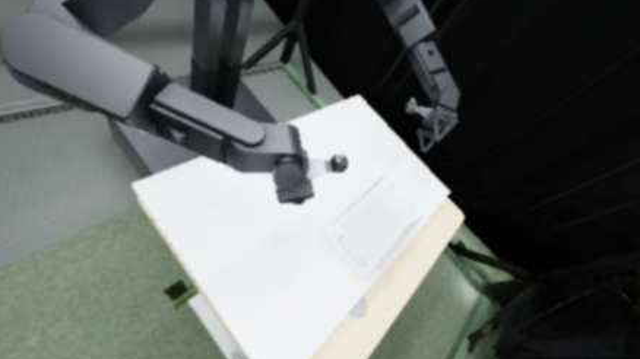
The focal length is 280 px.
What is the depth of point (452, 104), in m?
0.820
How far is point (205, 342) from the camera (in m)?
1.041
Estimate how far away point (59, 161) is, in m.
1.152
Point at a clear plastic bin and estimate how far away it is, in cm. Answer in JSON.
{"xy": [379, 212], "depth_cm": 81.2}
